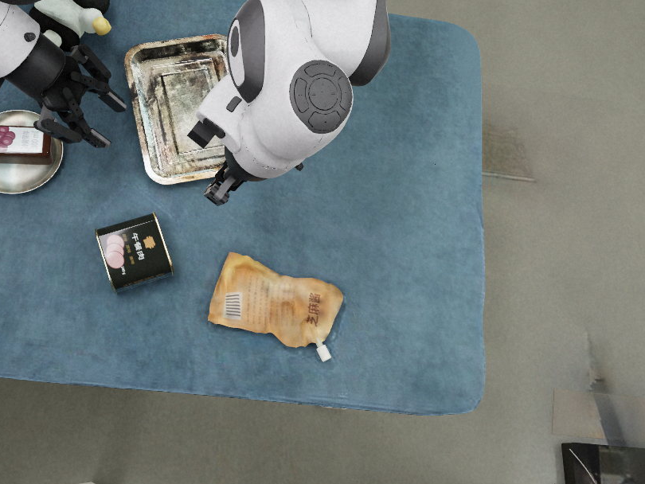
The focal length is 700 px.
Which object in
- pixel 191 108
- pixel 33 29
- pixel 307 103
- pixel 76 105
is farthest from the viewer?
pixel 191 108

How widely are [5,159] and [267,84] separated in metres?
0.53

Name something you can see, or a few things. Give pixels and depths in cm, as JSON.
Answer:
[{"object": "black luncheon meat can", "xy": [134, 250], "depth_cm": 99.9}, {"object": "orange spout pouch", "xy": [283, 296], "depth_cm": 105.5}]

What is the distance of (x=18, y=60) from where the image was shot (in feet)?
2.71

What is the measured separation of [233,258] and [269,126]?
0.39 metres

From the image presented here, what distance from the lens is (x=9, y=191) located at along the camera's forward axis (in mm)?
1039

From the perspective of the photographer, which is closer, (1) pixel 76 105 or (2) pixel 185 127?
(1) pixel 76 105

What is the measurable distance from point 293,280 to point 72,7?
0.56 metres

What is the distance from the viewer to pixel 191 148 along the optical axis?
111.6 centimetres

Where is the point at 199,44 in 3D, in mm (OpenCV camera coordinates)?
(-208, -334, 1162)

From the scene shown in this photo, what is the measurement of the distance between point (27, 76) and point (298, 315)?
0.50 meters

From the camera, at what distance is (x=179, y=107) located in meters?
1.13

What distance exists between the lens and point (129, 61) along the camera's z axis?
3.695 feet

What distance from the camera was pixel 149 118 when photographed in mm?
1119

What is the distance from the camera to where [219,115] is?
31.08 inches

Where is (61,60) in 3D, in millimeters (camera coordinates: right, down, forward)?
(-333, -231, 874)

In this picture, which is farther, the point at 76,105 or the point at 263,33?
the point at 76,105

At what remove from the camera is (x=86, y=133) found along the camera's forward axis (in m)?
0.93
